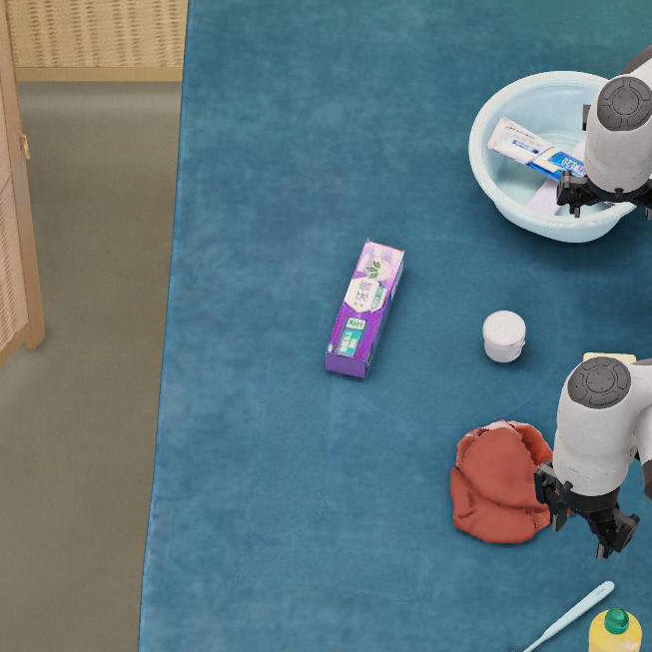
* **viewer distance to the purple toothpaste box at <384, 281> (m):** 4.55
* **camera-nearest of the spot at pixel <320, 117> and the spot at pixel <125, 31>:** spot at pixel <320, 117>
* **more distant: the spot at pixel <267, 59> or the spot at pixel <104, 77>:** spot at pixel <104, 77>
* **camera range to the spot at pixel <646, 397> (m):** 3.89
